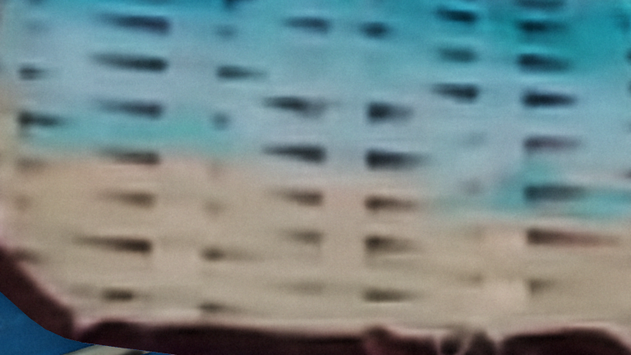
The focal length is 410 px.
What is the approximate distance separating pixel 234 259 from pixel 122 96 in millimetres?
39

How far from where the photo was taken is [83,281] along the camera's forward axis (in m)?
0.08

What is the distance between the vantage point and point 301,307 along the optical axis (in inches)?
3.00

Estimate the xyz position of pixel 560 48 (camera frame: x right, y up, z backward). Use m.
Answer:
(0.050, 0.026, -0.082)

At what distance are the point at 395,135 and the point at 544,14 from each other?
1.57 inches

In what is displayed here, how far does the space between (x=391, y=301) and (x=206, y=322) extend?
35 millimetres

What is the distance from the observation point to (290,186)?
79 mm

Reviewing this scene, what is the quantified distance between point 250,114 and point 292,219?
22mm

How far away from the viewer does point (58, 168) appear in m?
0.08

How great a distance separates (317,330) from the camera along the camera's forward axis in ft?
0.25

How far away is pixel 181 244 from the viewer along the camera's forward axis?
0.08 m

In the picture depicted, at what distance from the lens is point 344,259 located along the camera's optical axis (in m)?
0.08

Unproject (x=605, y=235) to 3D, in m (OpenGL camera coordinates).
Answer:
(0.056, -0.011, -0.078)

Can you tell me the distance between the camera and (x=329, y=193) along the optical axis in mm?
79

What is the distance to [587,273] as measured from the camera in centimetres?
7.7

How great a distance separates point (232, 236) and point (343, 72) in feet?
0.13

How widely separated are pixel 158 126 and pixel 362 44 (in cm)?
4.4

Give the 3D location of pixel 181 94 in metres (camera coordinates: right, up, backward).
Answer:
(-0.027, 0.016, -0.081)
